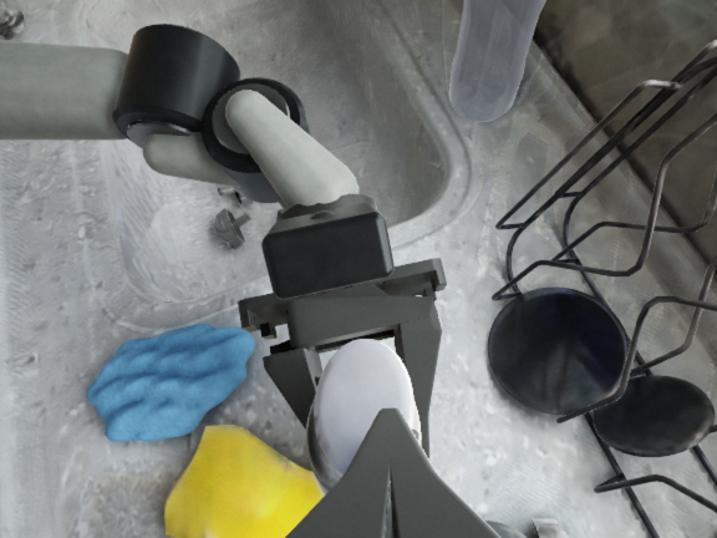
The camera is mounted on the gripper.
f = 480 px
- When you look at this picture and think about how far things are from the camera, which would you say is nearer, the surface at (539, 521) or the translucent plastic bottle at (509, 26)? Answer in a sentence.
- Between the surface at (539, 521) and the translucent plastic bottle at (509, 26), the one closer to the camera is the surface at (539, 521).
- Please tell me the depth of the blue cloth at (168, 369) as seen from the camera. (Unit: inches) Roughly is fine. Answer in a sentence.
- In camera coordinates, the blue cloth at (168, 369) has a depth of 14 inches.
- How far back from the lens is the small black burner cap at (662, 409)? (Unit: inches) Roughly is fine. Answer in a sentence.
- The z-distance from the camera to the small black burner cap at (662, 409) is 12 inches.
